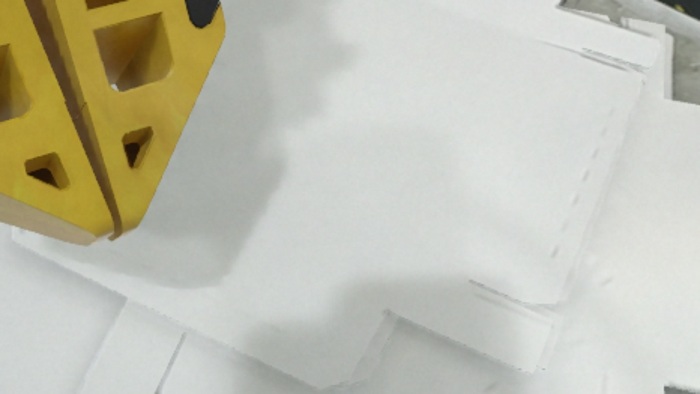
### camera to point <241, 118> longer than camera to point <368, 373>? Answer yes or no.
Yes.

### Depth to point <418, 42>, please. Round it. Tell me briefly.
The distance from the camera to point <418, 42> is 0.25 m.

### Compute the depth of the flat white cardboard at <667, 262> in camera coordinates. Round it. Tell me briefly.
The estimated depth of the flat white cardboard at <667, 262> from the camera is 0.20 m.

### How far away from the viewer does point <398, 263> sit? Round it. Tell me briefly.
The camera is separated from point <398, 263> by 0.20 m.

